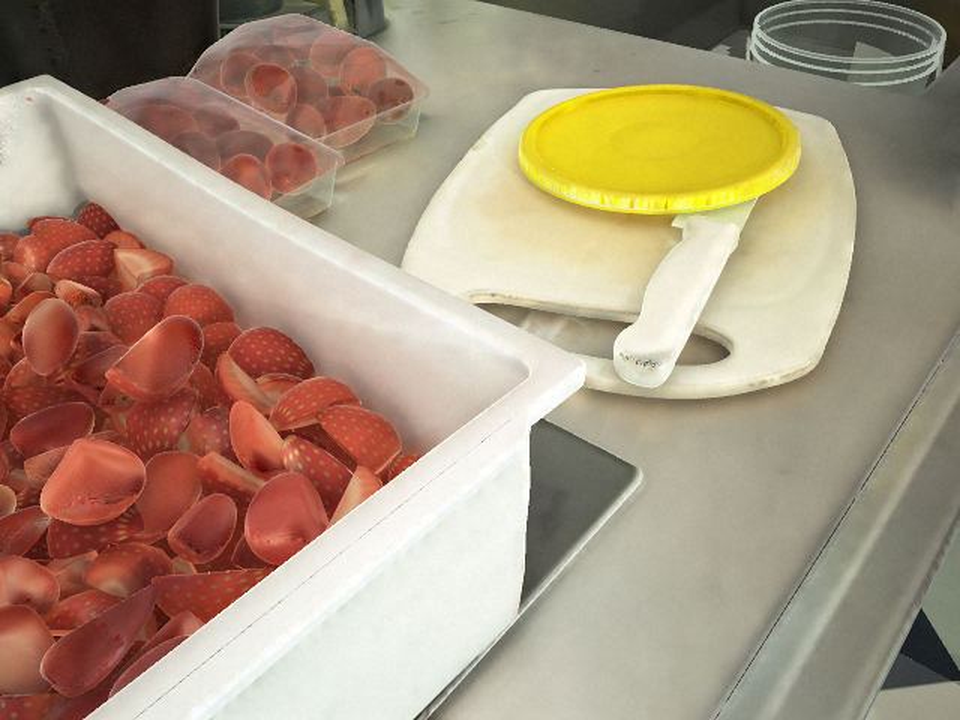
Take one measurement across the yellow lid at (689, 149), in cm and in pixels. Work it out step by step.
Physical size ≈ 16.0 cm
Edge pixels: (519, 149), (800, 149)
Size in the image = 800 − 519 = 281 px
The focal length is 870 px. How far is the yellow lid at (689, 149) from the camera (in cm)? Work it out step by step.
Distance = focal length × physical size / size in the image = 870 × 16.0 / 281 = 49.5 cm
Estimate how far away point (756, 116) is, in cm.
54.2
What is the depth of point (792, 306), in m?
0.409
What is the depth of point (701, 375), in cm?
37.3
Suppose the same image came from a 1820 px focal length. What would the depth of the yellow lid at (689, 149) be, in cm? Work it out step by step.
Distance = focal length × physical size / size in the image = 1820 × 16.0 / 281 = 103.6 cm
